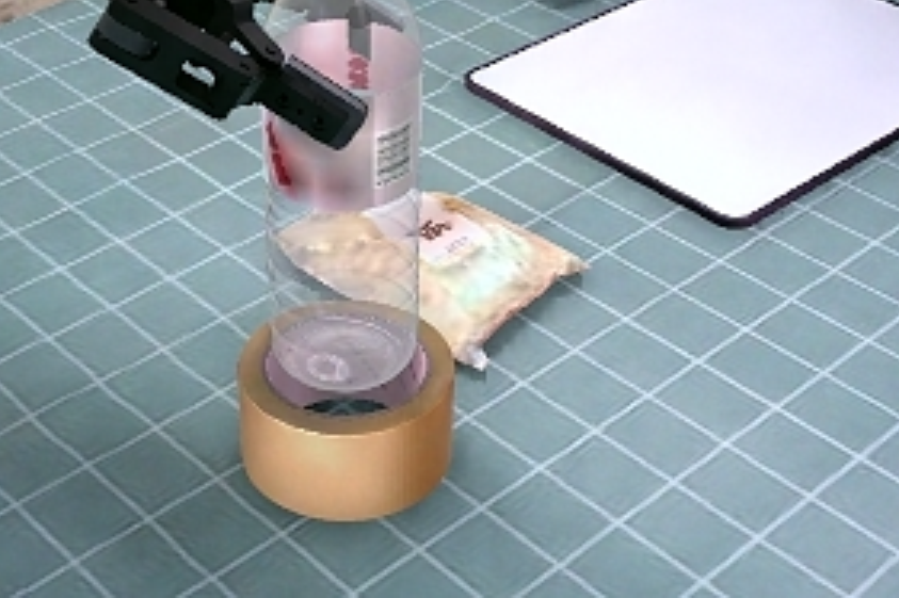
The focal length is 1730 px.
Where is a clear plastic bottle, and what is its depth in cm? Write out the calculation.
Location: (331, 314)
Edges: (266, 175), (419, 175)
Size in the image = 419 - 266 = 153 px
Physical size: about 6.2 cm
Depth = focal length * physical size / size in the image = 1730 * 6.2 / 153 = 70.1 cm
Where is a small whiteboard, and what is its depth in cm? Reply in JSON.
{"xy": [708, 87], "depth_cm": 108.7}
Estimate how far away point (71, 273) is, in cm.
92.4
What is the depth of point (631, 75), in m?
1.100
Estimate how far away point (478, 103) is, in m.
1.081
